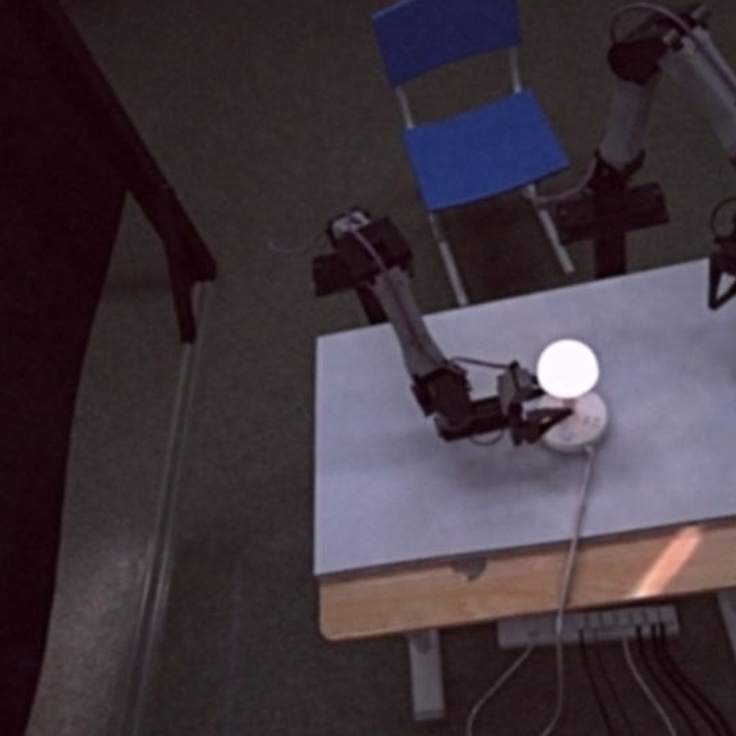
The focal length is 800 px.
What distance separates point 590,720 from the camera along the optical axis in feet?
5.317

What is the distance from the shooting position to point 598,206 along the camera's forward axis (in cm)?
151.7

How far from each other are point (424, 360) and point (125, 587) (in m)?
1.261

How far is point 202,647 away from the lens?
76.59 inches

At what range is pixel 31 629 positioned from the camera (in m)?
2.016

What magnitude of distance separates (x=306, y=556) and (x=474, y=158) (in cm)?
114.0

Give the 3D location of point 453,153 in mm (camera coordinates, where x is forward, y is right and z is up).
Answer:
(2192, 235, 584)

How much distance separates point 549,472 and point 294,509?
0.975 metres

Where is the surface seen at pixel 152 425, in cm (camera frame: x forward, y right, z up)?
(241.4, -65.0, -17.4)

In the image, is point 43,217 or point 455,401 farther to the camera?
point 43,217

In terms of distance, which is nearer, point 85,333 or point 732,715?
point 732,715

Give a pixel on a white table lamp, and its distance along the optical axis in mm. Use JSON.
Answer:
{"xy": [564, 360], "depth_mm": 1177}

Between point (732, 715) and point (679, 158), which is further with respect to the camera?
point (679, 158)

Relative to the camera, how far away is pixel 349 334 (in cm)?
157.3

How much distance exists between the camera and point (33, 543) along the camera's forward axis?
2.123 metres

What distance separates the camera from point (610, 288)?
147.3 centimetres

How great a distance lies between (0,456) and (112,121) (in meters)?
0.937

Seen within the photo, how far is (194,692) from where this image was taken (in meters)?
1.883
